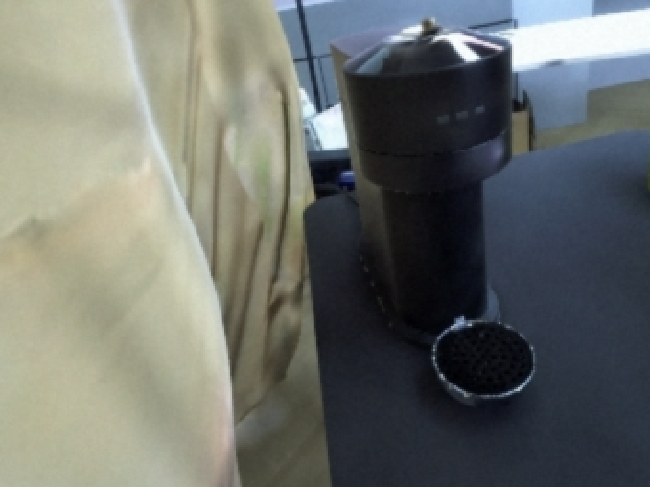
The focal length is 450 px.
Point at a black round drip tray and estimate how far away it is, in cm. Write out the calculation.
Pixel: (497, 359)
Opposite edges: (433, 357), (534, 370)
Span in pixels = sqrt((534 - 433)**2 + (370 - 357)**2) = 102 px
Physical span ~ 8.7 cm
Distance = focal length * physical span / span in pixels = 450 * 8.7 / 102 = 38.4 cm
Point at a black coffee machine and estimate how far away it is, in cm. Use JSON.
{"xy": [443, 121], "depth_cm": 32.6}
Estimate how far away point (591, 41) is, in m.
1.737
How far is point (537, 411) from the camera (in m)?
0.392
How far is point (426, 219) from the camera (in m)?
0.407
